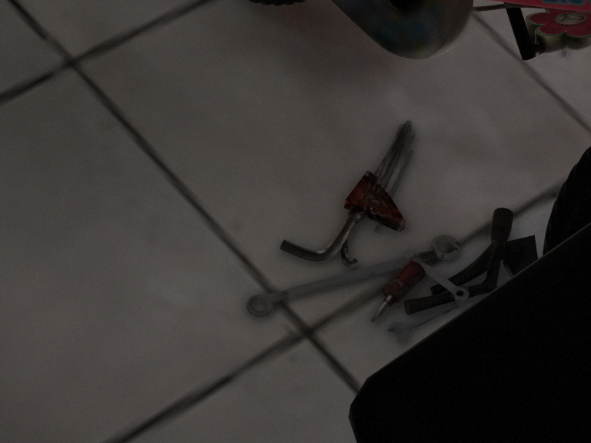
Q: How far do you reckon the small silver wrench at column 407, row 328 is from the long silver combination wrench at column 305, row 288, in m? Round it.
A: roughly 0.1 m
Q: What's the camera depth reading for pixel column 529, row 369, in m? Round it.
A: roughly 1.1 m
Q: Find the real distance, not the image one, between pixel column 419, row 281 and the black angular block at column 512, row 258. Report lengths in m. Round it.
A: roughly 0.1 m
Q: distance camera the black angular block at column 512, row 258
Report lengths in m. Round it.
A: roughly 2.3 m
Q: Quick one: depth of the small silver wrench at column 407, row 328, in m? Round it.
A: roughly 2.3 m
